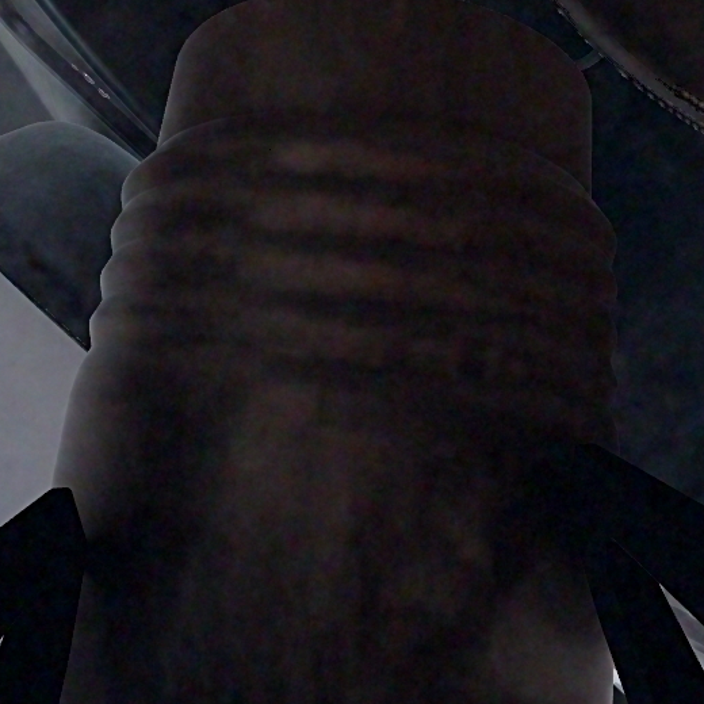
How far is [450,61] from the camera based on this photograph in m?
0.124

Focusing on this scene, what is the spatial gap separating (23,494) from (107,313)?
0.510 metres

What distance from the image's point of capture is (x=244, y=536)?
0.104 meters

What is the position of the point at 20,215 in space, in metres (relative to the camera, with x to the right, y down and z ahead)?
(-0.159, -0.065, 0.320)

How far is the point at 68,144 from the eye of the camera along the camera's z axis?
13.79 inches

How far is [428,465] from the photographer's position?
0.349 ft

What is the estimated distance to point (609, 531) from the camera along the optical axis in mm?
101

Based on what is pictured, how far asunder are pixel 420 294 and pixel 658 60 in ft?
0.613

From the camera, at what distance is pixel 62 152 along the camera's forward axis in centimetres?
34.5

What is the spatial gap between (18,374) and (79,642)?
524mm

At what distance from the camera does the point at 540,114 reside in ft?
0.433

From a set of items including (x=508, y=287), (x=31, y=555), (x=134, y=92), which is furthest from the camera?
(x=134, y=92)

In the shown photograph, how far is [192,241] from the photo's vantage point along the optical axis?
0.119 meters

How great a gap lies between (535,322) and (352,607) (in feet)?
0.181

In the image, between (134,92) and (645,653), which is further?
(134,92)

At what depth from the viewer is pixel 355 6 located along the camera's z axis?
4.88 inches

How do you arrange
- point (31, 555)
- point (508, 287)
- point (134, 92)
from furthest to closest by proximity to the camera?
1. point (134, 92)
2. point (508, 287)
3. point (31, 555)

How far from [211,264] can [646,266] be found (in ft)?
0.887

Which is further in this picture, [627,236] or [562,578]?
[627,236]

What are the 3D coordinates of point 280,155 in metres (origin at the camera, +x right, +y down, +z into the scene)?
(-0.012, -0.034, 0.116)

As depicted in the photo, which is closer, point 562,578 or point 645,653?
point 645,653

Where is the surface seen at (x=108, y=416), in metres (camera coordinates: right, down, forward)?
(-0.042, 0.011, 0.120)

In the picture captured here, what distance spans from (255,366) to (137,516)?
0.030 metres
